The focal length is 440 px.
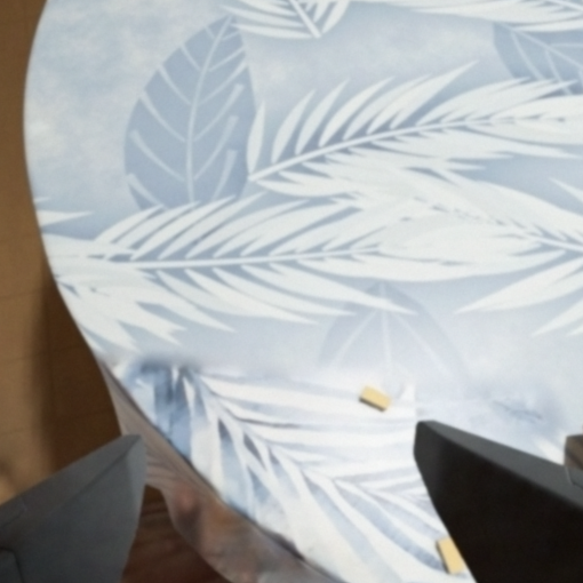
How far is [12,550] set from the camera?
0.046m

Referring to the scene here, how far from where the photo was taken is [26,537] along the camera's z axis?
0.049 m

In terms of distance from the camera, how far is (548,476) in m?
0.069

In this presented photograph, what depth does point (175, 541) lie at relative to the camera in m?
0.866

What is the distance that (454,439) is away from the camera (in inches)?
3.47

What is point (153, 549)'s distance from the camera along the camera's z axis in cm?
85.5

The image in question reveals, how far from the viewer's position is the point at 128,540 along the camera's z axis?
0.258 feet

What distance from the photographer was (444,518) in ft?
0.290

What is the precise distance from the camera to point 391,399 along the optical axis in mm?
300
